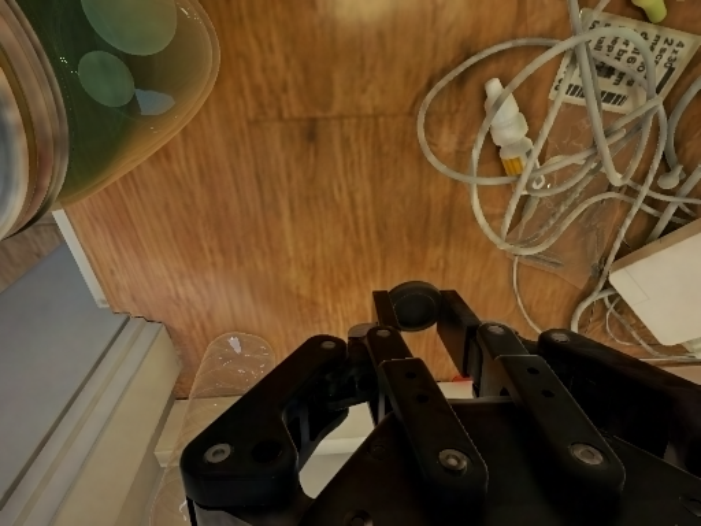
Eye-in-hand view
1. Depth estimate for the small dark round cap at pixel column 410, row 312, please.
17.0 centimeters
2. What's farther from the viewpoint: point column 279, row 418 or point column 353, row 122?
point column 353, row 122
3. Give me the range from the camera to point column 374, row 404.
12.4 centimeters
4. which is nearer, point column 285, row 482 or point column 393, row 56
point column 285, row 482
